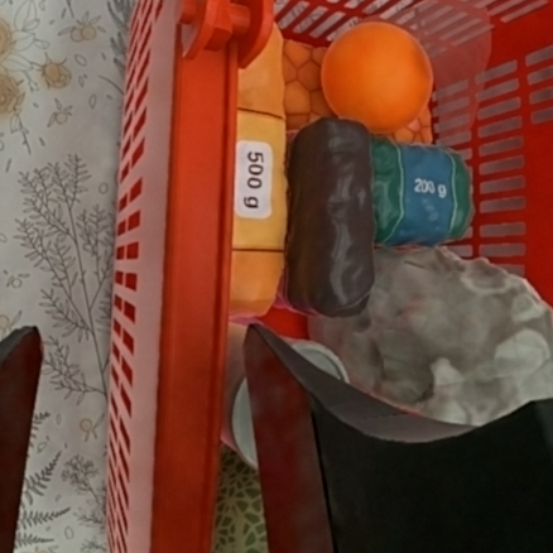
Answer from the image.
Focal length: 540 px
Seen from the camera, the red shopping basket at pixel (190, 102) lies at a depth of 115 mm.
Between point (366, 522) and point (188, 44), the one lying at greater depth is point (188, 44).
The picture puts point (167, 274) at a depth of 115 mm.
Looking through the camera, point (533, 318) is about 261 mm away.
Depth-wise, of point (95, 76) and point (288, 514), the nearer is point (288, 514).
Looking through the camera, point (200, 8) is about 103 mm away.
